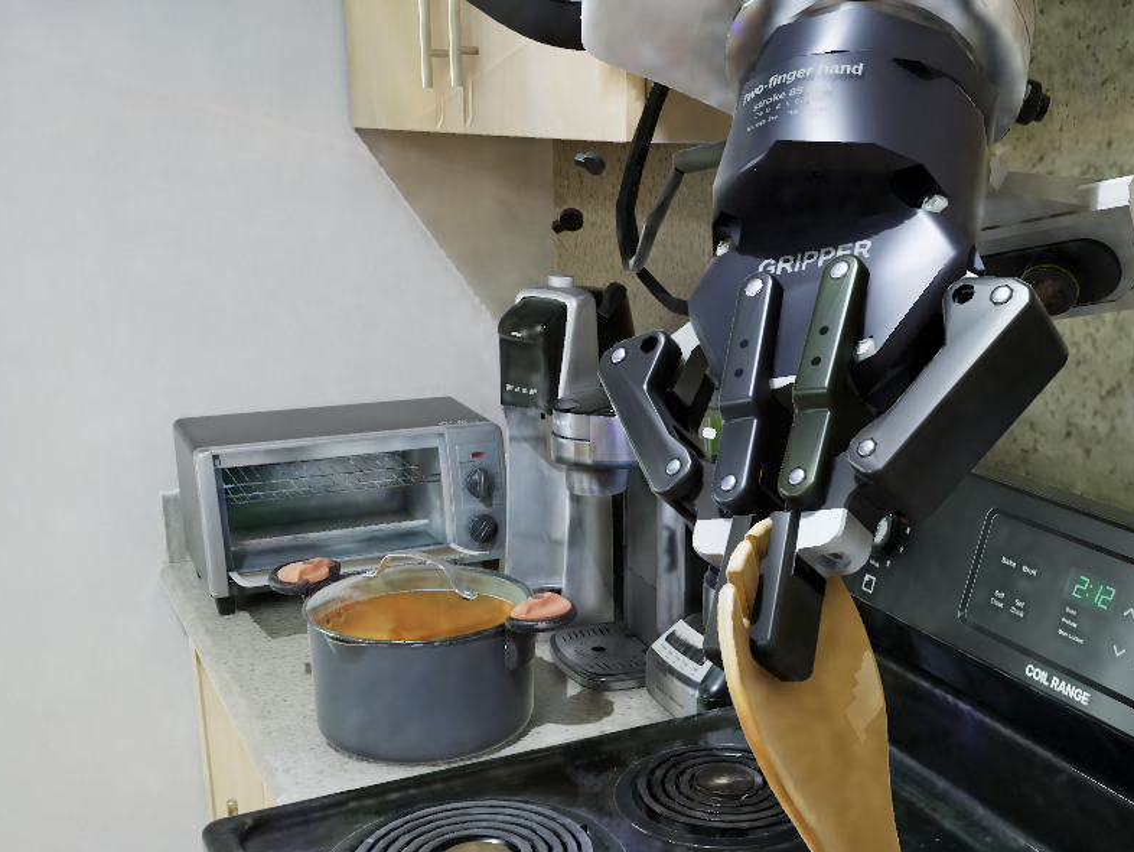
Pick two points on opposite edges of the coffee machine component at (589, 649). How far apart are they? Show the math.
Actual span ~ 9.1 cm
Edge pixels: (561, 649), (640, 649)
Span in the image = 640 - 561 = 79 px
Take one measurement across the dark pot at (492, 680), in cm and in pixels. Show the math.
Actual span ~ 21.6 cm
Edge pixels: (314, 701), (533, 671)
Span in the image = sqrt((533 - 314)**2 + (701 - 671)**2) = 221 px
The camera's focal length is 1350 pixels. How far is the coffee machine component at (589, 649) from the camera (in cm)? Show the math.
Distance = focal length * actual span / span in the image = 1350 * 9.1 / 79 = 155.5 cm
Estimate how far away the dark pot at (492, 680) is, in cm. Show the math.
Distance = focal length * actual span / span in the image = 1350 * 21.6 / 221 = 131.9 cm
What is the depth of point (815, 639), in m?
0.329
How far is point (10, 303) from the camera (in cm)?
170.9
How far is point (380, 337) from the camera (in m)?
1.950
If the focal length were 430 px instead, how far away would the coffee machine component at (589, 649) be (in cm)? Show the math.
Distance = focal length * actual span / span in the image = 430 * 9.1 / 79 = 49.5 cm
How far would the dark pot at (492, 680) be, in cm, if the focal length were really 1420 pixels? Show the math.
Distance = focal length * actual span / span in the image = 1420 * 21.6 / 221 = 138.8 cm
